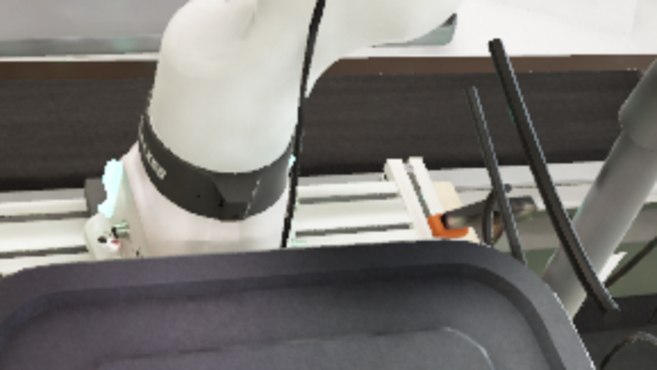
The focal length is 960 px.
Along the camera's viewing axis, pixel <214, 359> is 54.0 cm out.
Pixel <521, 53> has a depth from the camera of 119.3 cm.
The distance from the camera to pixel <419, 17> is 56.1 cm.
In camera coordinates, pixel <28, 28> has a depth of 99.4 cm.
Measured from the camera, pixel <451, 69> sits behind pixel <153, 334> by 62.9 cm.
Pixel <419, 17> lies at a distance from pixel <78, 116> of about 147.9 cm.
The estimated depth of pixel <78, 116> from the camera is 192.7 cm.
